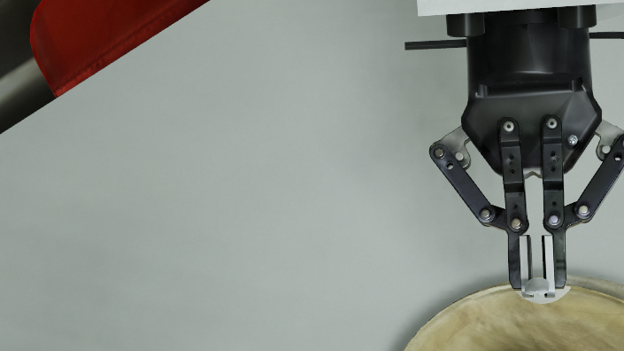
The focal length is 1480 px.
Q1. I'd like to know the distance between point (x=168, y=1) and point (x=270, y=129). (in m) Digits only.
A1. 0.30

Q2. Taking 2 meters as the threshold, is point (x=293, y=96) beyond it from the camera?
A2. No.

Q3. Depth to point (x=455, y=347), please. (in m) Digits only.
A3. 1.14

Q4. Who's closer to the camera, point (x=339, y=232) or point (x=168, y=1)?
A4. point (x=339, y=232)

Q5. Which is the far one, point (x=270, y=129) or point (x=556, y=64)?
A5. point (x=270, y=129)

